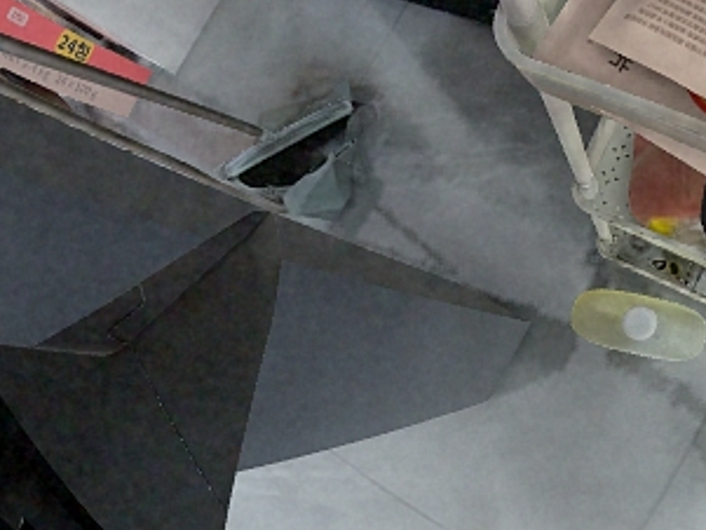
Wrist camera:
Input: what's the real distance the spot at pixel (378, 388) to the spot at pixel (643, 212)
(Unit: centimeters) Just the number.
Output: 29.0
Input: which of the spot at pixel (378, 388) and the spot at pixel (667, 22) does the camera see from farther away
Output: spot at pixel (378, 388)
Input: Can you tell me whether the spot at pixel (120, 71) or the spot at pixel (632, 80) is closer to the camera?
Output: spot at pixel (632, 80)
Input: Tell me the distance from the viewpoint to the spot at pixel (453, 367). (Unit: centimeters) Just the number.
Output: 61.4
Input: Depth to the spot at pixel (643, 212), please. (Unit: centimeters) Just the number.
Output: 48.5
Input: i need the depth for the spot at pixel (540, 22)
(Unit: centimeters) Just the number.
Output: 23.8
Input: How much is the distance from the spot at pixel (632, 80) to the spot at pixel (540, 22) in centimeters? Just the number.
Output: 5.1
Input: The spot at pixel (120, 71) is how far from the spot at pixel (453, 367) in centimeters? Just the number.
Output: 111.1
